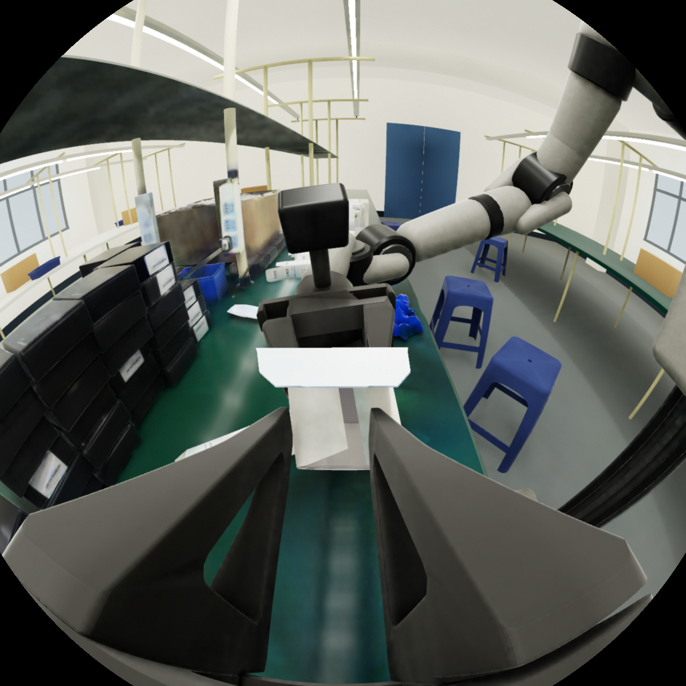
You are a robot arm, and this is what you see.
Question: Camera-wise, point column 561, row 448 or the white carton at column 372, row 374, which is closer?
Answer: The white carton at column 372, row 374

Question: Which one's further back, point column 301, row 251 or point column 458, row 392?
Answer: Point column 458, row 392

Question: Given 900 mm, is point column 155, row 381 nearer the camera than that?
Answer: Yep

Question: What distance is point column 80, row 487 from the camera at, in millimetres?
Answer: 195 mm

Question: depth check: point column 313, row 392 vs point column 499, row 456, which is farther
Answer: Point column 499, row 456

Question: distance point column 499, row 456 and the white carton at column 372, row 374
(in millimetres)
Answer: 1319 mm

